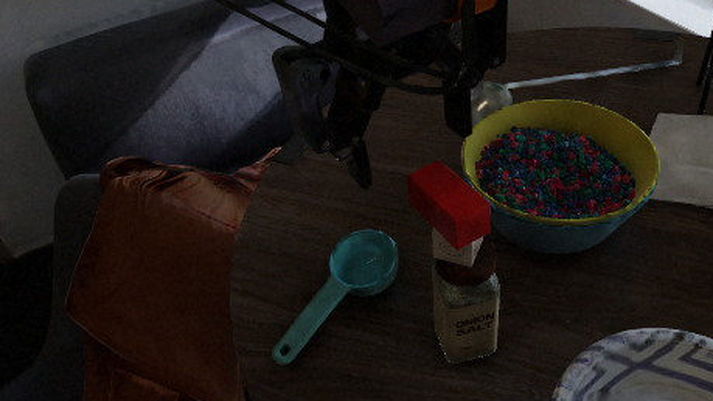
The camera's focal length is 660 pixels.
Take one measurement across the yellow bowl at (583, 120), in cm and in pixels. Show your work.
Actual size ≈ 17.5 cm
Edges: (461, 163), (660, 163)
Size in pixels = 660 - 461 = 199 px
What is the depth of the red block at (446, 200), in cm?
46.1
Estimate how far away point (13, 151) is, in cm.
195.0
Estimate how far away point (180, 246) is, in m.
1.02
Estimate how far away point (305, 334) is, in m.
0.56
